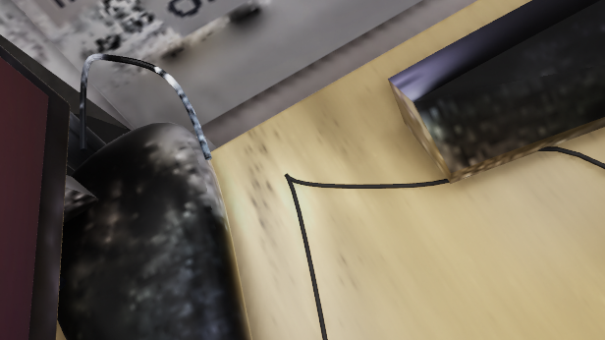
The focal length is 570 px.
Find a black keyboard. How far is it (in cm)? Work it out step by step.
Position in the image: (587, 73)
Edge pixels: (520, 6), (587, 133)
Size in pixels = sqrt((587 - 520)^2 + (133 - 6)^2) = 144 px
True size ≈ 7.4 cm
Depth = focal length * true size / size in pixels = 570 * 7.4 / 144 = 29.3 cm
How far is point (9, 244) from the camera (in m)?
0.170
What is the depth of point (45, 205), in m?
0.194
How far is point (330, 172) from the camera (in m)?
0.320
